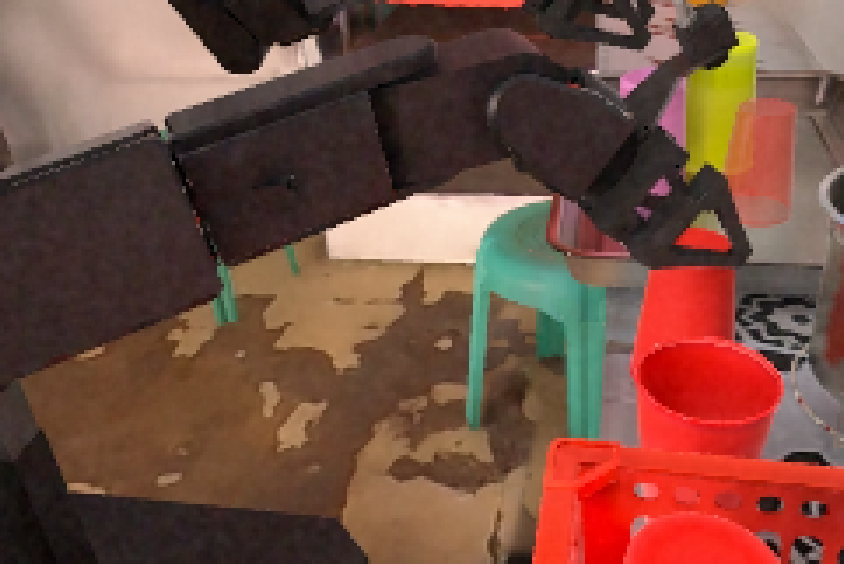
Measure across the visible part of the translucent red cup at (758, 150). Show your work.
Actual size ≈ 12.0 cm
Edges: (756, 227), (761, 98)
Size in the image = √((761 - 756)² + (227 - 98)²) = 129 px
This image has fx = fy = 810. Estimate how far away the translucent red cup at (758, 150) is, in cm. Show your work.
Distance from the camera = focal length × actual size / size in the image = 810 × 12.0 / 129 = 75.3 cm
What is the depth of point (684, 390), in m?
0.477
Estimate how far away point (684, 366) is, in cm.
47.0
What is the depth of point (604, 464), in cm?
32.8
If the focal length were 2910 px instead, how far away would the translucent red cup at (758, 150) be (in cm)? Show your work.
Distance from the camera = focal length × actual size / size in the image = 2910 × 12.0 / 129 = 270.7 cm
